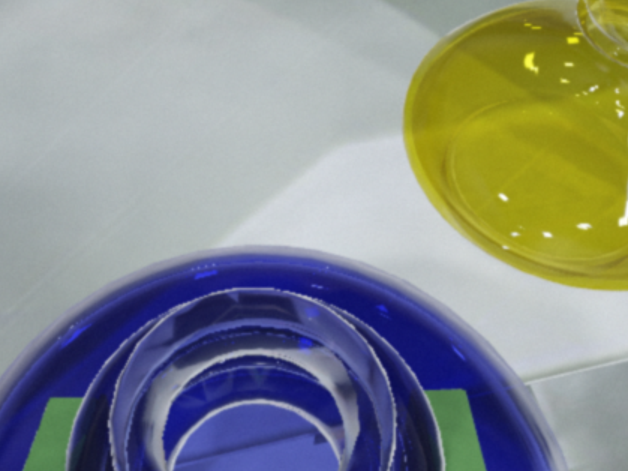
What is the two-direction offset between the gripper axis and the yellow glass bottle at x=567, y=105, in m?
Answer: Move 0.109 m to the right and 0.016 m up.
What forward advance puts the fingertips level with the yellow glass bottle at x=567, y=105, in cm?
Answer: Around 15.7 cm forward.
